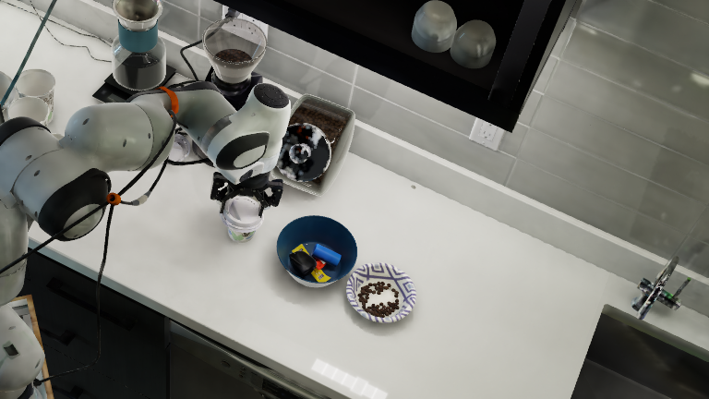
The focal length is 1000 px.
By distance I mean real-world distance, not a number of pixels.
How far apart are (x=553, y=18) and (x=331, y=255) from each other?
2.827 ft

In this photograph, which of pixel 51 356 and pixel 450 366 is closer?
pixel 450 366

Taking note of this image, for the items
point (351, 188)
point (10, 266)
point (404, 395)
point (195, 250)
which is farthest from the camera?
point (351, 188)

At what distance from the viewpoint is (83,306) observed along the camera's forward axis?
2.188 meters

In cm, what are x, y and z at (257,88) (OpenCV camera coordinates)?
(-17.7, -20.2, 181.8)

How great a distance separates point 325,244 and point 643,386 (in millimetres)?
856

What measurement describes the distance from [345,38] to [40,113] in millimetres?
887

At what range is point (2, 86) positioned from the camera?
2340 mm

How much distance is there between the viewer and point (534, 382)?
2.104 meters

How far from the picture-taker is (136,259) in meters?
2.143

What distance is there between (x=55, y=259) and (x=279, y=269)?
0.480 metres

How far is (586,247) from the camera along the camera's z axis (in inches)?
89.94

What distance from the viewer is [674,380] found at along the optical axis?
2.350 metres

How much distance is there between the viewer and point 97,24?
2.485 m

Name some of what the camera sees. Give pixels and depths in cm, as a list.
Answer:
- coffee grinder component (244, 48): 209.0 cm
- glass coffee carafe (128, 50): 231.7 cm
- cup (436, 32): 167.5 cm

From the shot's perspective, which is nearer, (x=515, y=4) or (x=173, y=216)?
(x=515, y=4)

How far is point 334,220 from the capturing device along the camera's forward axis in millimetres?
2200

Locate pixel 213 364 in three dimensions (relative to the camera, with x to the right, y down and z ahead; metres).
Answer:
(-0.304, 0.356, 2.162)
